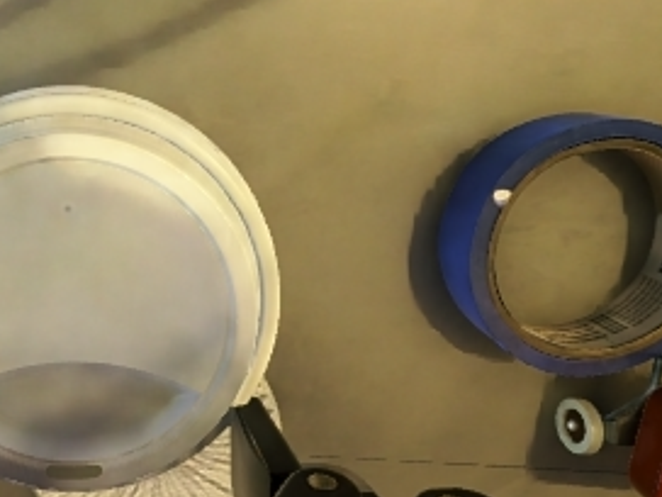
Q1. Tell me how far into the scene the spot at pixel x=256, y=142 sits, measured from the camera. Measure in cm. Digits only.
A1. 26.2

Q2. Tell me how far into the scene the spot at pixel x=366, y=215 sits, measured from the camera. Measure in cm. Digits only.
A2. 28.4

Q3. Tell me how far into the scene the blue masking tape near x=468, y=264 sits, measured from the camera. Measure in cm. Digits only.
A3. 27.4

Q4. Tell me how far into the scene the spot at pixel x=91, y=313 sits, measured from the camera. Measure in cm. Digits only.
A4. 13.1

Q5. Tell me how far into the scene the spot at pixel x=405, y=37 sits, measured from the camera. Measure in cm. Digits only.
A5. 26.9

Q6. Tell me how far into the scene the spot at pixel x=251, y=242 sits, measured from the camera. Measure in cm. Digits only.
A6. 14.5

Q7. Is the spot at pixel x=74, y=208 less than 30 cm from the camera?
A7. yes

